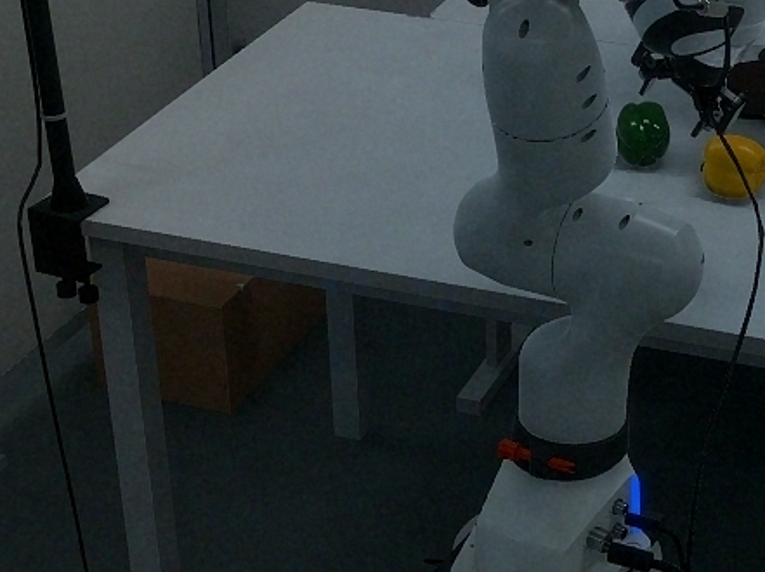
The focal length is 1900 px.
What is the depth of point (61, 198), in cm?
236.7
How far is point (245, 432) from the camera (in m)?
3.33
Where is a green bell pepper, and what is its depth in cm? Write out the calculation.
Position in the image: (642, 118)
Edges: (642, 102), (642, 166)
Apparent size = 166 − 102 = 64 px
Physical size ≈ 8.7 cm
Distance from the camera = focal length × physical size / apparent size = 1900 × 8.7 / 64 = 258.3 cm
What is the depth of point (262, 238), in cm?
232.8
